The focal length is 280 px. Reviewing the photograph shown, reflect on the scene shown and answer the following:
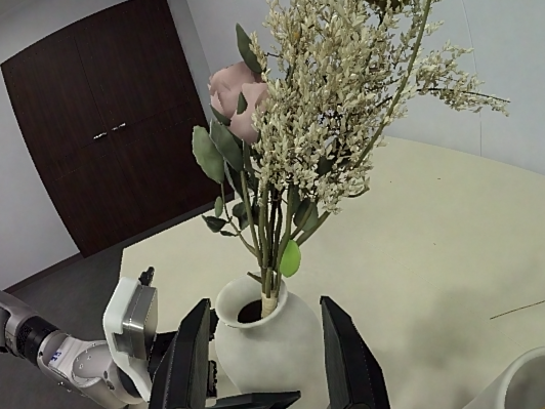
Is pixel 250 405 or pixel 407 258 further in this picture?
pixel 407 258

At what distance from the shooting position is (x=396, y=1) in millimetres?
90

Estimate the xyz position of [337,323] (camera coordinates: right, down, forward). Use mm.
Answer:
(24, 43, 95)

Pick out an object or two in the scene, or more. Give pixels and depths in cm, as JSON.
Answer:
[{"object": "flower bouquet", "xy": [249, 123], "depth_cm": 14.3}]

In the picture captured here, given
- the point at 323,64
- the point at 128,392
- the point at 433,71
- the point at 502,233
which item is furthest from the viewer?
the point at 502,233

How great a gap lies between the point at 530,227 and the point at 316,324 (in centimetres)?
38.0

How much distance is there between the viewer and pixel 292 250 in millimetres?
139

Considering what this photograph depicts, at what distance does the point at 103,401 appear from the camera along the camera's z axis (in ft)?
0.57

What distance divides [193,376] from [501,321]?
0.30 m

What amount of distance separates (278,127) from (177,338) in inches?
3.21

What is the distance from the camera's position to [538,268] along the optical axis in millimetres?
233

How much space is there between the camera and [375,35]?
92mm

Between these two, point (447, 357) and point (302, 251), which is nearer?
point (447, 357)

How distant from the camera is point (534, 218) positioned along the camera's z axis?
0.992 feet

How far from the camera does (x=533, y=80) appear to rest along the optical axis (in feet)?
1.08

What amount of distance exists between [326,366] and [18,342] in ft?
1.05

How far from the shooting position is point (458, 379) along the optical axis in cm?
17.8

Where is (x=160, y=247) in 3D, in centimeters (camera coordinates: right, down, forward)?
(-23.5, 9.0, 55.2)
